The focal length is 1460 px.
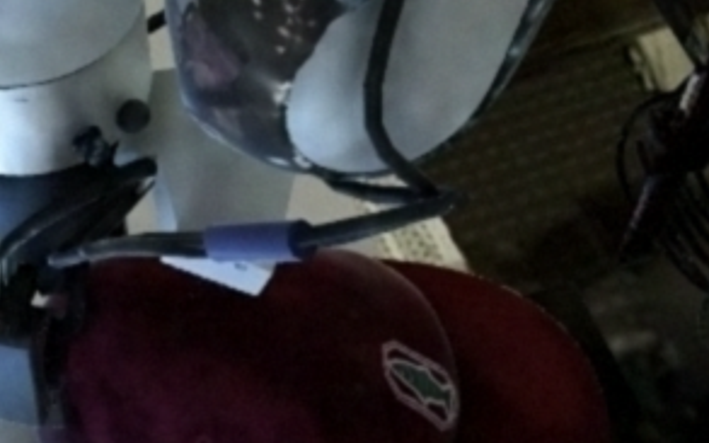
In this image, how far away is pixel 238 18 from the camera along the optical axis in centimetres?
37.1

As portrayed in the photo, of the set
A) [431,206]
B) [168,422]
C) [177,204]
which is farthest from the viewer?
[168,422]

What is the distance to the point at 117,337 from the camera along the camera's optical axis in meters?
0.61

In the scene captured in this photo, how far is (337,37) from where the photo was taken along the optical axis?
370 millimetres

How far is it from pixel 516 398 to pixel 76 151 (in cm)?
30.4

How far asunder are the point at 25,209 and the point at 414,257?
48.9 centimetres

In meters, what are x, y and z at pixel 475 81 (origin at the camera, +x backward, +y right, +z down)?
(-0.397, 0.033, -0.038)

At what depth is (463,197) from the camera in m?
0.38

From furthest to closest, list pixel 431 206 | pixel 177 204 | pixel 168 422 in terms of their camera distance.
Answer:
pixel 168 422, pixel 177 204, pixel 431 206

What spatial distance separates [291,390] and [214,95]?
0.24m

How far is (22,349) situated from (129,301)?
0.08m

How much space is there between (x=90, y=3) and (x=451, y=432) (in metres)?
0.31

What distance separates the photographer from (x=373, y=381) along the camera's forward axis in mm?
641

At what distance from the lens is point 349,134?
1.281 feet

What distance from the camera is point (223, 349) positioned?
23.59 inches

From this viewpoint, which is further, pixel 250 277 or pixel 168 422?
pixel 168 422

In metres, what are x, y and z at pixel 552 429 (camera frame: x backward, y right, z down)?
(-0.714, 0.095, 0.100)

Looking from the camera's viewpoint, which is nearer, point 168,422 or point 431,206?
point 431,206

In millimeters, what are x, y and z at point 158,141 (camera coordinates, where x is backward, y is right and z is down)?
(-506, -69, -28)

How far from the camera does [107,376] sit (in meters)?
0.61

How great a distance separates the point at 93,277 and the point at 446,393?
175 mm

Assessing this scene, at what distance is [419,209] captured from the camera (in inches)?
14.79
